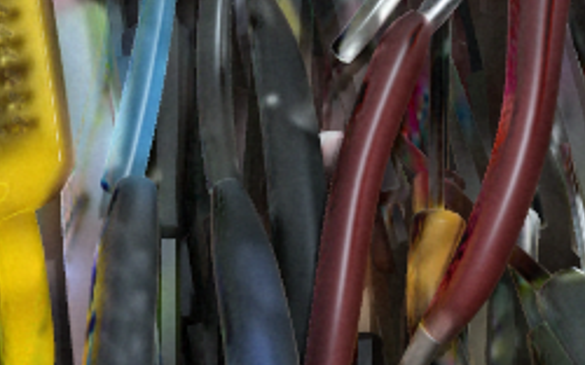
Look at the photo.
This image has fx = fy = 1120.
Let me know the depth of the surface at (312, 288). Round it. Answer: 11 inches
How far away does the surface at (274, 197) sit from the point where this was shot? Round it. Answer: 12 inches
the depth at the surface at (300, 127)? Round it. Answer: 12 inches
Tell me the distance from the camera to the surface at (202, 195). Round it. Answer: 14 inches
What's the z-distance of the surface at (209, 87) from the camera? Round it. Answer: 12 inches
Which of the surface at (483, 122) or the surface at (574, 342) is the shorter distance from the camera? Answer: the surface at (574, 342)
